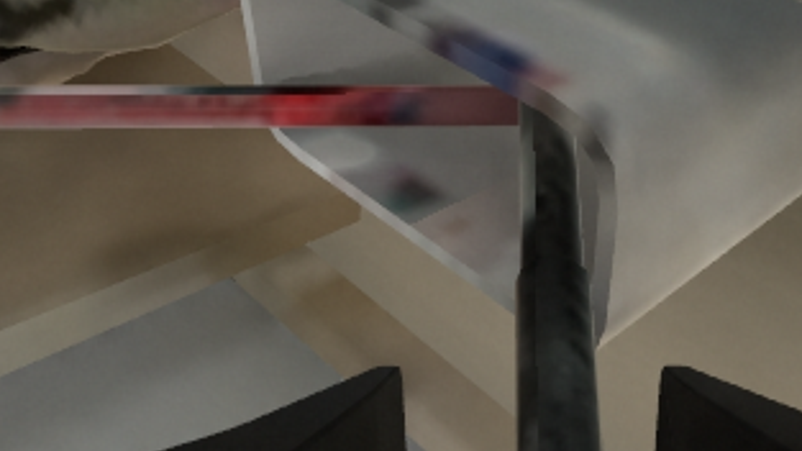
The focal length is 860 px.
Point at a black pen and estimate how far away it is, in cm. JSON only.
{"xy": [564, 308], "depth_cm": 11.3}
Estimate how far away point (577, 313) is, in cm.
11.3
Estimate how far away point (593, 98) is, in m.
0.105
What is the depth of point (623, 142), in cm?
10.5
